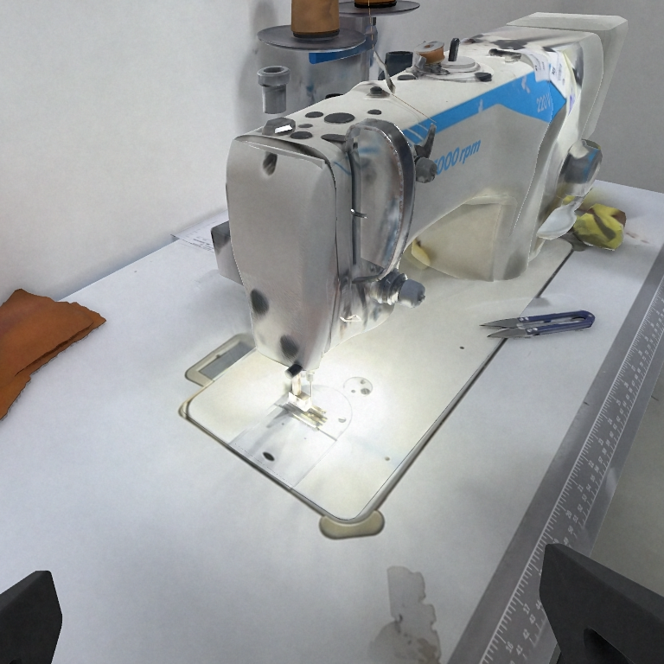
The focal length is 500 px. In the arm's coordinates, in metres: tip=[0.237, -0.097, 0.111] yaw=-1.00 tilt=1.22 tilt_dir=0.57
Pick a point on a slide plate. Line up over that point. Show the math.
Slide plate: at (267, 443)
Spot straight below the gripper: below the image
Gap right in the image ≈ -0.018 m
Gap up in the image ≈ 0.194 m
Image right, in the arm's axes = (cos(yaw), sin(yaw)) = (cos(-1.00), sin(-1.00)) = (0.540, -0.841)
Image up, in the arm's axes = (-sin(yaw), cos(yaw)) = (0.841, 0.540)
Move = gap right · image right + gap up · image up = -0.018 · (0.540, -0.841) + 0.194 · (0.841, 0.540) = (0.153, 0.120) m
Target = tip + move = (0.237, -0.097) + (0.153, 0.120) = (0.390, 0.023) m
Length of the move = √(0.153² + 0.120²) = 0.194 m
Lined up before the move (within 0.02 m)? 0.194 ≥ 0.02, so no
